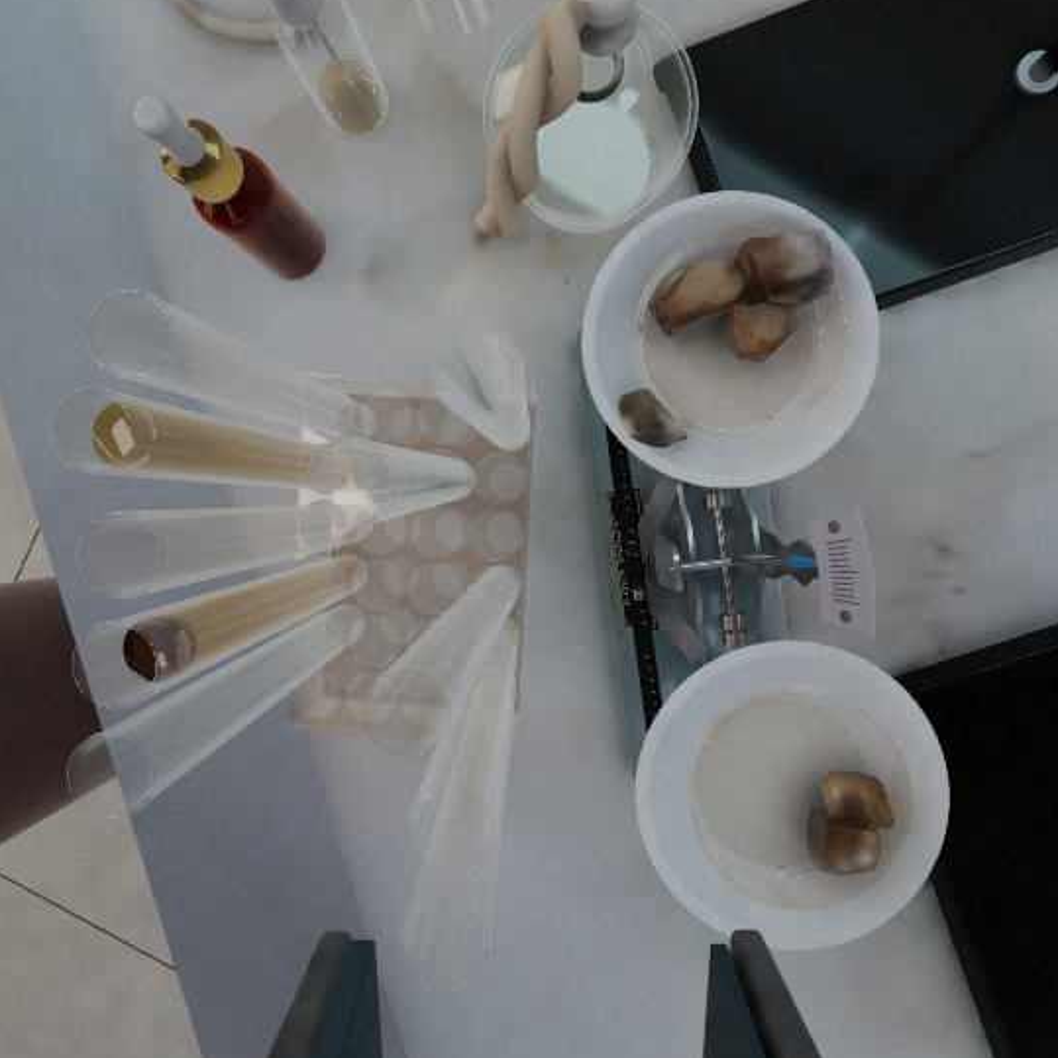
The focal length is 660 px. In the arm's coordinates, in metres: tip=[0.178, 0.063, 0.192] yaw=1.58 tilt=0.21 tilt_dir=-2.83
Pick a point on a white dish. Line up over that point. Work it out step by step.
White dish: at (782, 772)
Spot straight below the gripper: (563, 659)
Offset right in the image: about 0.062 m
Offset up in the image: about -0.009 m
Image right, in the arm's axes = (cos(yaw), sin(yaw)) = (cos(1.58), sin(1.58)) = (-0.009, 1.000)
Image up, in the arm's axes = (-sin(yaw), cos(yaw)) = (-1.000, -0.009)
Move = offset right * image right + offset up * image up = 0.062 * (-0.009, 1.000) + (-0.009) * (-1.000, -0.009) = (0.008, 0.062) m
Target = tip + move = (0.178, 0.063) + (0.008, 0.062) = (0.186, 0.125) m
Length of the move = sqrt(0.008^2 + 0.062^2) = 0.063 m
Lined up already (within 0.02 m)? 0.063 >= 0.02, so no
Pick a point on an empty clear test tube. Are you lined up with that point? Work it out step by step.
Empty clear test tube: at (489, 370)
Spot straight below the gripper: (563, 659)
Offset right in the image: about -0.016 m
Offset up in the image: about 0.099 m
Image right, in the arm's axes = (cos(yaw), sin(yaw)) = (cos(1.58), sin(1.58)) = (-0.009, 1.000)
Image up, in the arm's axes = (-sin(yaw), cos(yaw)) = (-1.000, -0.009)
Move = offset right * image right + offset up * image up = -0.016 * (-0.009, 1.000) + 0.099 * (-1.000, -0.009) = (-0.099, -0.017) m
Target = tip + move = (0.178, 0.063) + (-0.099, -0.017) = (0.079, 0.046) m
Length of the move = sqrt((-0.099)^2 + (-0.017)^2) = 0.100 m
Lined up (within 0.02 m)? 0.100 >= 0.02, so no
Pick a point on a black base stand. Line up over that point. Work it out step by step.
Black base stand: at (880, 114)
Spot straight below the gripper: (563, 659)
Offset right in the image: about 0.125 m
Offset up in the image: about 0.220 m
Image right, in the arm's axes = (cos(yaw), sin(yaw)) = (cos(1.58), sin(1.58)) = (-0.009, 1.000)
Image up, in the arm's axes = (-sin(yaw), cos(yaw)) = (-1.000, -0.009)
Move = offset right * image right + offset up * image up = 0.125 * (-0.009, 1.000) + 0.220 * (-1.000, -0.009) = (-0.221, 0.123) m
Target = tip + move = (0.178, 0.063) + (-0.221, 0.123) = (-0.043, 0.186) m
Length of the move = sqrt((-0.221)^2 + 0.123^2) = 0.253 m
Lined up already (within 0.02 m)? 0.253 >= 0.02, so no
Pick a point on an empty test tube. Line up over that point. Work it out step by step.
Empty test tube: at (138, 564)
Spot straight below the gripper: (563, 659)
Offset right in the image: about -0.089 m
Offset up in the image: about 0.053 m
Image right, in the arm's axes = (cos(yaw), sin(yaw)) = (cos(1.58), sin(1.58)) = (-0.009, 1.000)
Image up, in the arm's axes = (-sin(yaw), cos(yaw)) = (-1.000, -0.009)
Move = offset right * image right + offset up * image up = -0.089 * (-0.009, 1.000) + 0.053 * (-1.000, -0.009) = (-0.052, -0.089) m
Target = tip + move = (0.178, 0.063) + (-0.052, -0.089) = (0.126, -0.026) m
Length of the move = sqrt((-0.052)^2 + (-0.089)^2) = 0.103 m
Lined up already (within 0.02 m)? 0.103 >= 0.02, so no
